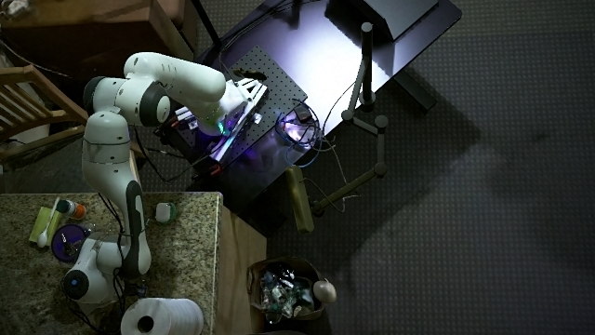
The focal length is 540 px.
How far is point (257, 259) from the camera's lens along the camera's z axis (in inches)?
94.74

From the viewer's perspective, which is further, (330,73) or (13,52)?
(13,52)

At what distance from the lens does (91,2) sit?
7.642ft

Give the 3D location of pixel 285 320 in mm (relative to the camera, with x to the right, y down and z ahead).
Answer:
(-55, 722, 2533)

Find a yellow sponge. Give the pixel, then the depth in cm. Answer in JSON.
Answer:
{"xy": [44, 221], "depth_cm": 175.5}

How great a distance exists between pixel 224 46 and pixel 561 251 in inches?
69.29

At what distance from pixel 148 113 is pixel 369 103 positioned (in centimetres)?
93.0

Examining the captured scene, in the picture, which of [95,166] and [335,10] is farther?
[335,10]

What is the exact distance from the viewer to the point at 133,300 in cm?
167.0

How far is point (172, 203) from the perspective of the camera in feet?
5.690

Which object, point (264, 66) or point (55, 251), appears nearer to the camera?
point (55, 251)

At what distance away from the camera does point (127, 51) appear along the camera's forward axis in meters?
2.529

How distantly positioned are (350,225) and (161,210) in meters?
1.154

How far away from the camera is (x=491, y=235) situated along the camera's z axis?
2.514 metres

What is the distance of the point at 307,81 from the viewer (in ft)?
6.685

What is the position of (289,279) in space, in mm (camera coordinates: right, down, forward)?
(-34, 476, 2279)

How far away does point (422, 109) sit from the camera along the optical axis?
267.1 cm

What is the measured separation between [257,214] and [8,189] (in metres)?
1.109
